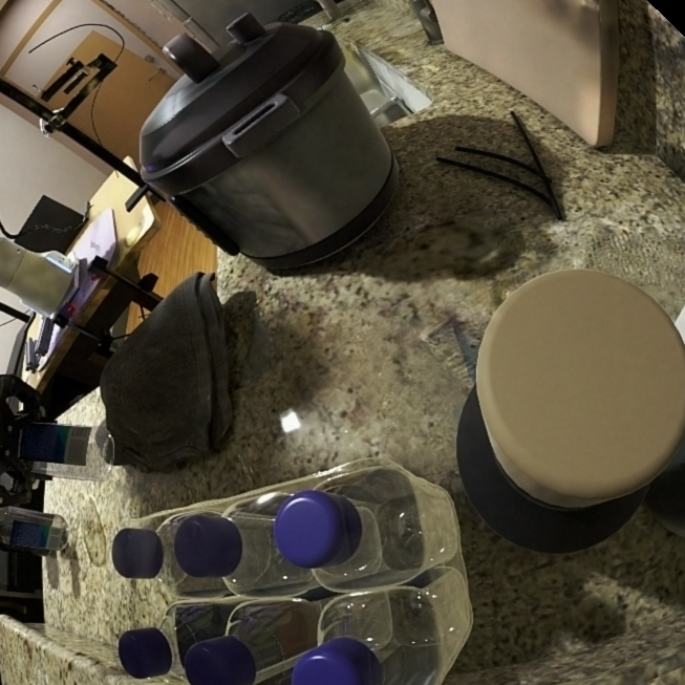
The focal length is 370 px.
Question: Answer this for the image: the cutting board at pixel (554, 87) closer to the camera than pixel (564, 520)? (yes/no)
Answer: No

Question: What is the Euclidean distance between pixel (330, 402) and the grey towel at pixel (151, 379) in centimeters? A rough figure will do. Spell it out.
Answer: Twenty-four centimetres

Question: how far away is the pressure cooker lid at pixel (275, 58) from the camera in this shot
Use centimeters. A rough figure will do. Spell it out.
Answer: Twenty-six centimetres

Question: Order pixel (69, 449) and pixel (522, 640) by distance to the camera: which is closest?
Answer: Pixel (522, 640)

Question: Measure the straight-line distance from the pressure cooker lid at pixel (275, 58) to pixel (69, 449). Use centimeters. A rough figure will do. Spell it out.
Answer: Forty-four centimetres

Question: In terms of distance from the camera, does pixel (413, 294) exceed pixel (82, 319)? (yes/no)
Answer: No

